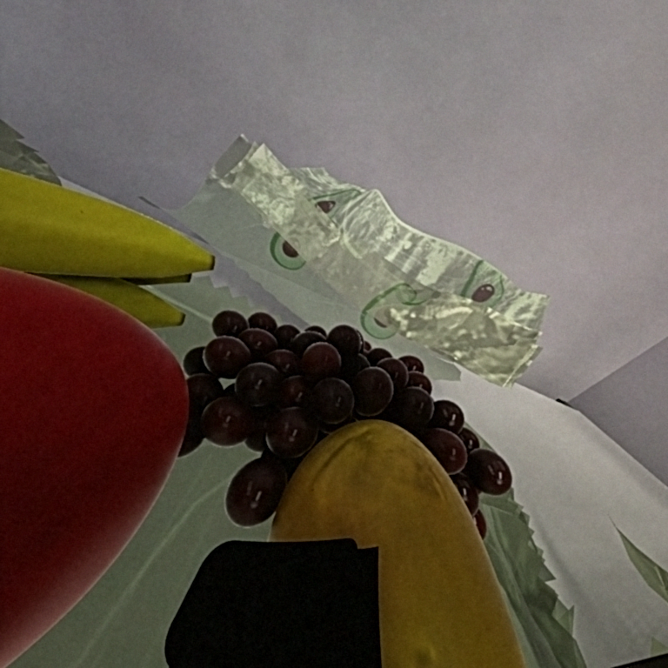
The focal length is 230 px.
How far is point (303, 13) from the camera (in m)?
0.20
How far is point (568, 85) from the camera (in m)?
0.23
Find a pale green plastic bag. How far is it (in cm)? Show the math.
Pixel: (236, 217)
Edges: (208, 173), (525, 369)
Span in the image = sqrt((525 - 208)^2 + (369 - 173)^2) = 373 px
True span: about 32.8 cm
Distance = focal length * true span / span in the image = 230 * 32.8 / 373 = 20.2 cm
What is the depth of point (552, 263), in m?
0.35
